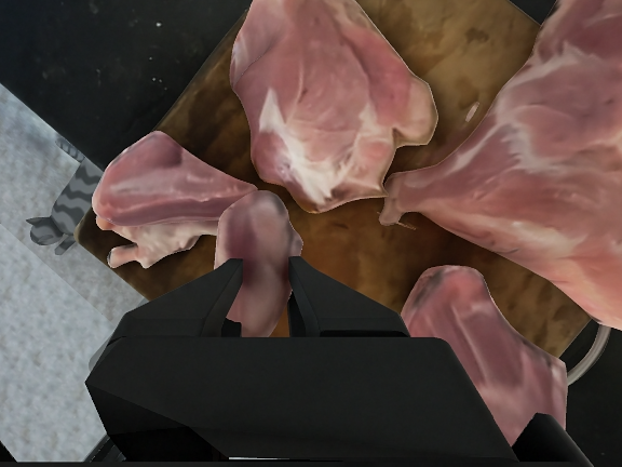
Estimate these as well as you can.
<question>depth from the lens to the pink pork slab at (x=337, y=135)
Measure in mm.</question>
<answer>Approximately 178 millimeters.</answer>
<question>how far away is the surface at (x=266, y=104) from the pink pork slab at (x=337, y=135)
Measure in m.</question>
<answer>roughly 0.043 meters</answer>
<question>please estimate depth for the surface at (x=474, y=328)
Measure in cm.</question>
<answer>17.0 centimeters.</answer>
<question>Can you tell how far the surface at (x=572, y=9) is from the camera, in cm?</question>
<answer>Roughly 20.4 centimeters.</answer>
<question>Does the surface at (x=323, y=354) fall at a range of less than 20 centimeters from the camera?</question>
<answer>yes</answer>
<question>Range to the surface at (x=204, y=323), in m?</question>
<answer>It's 0.065 meters away.</answer>
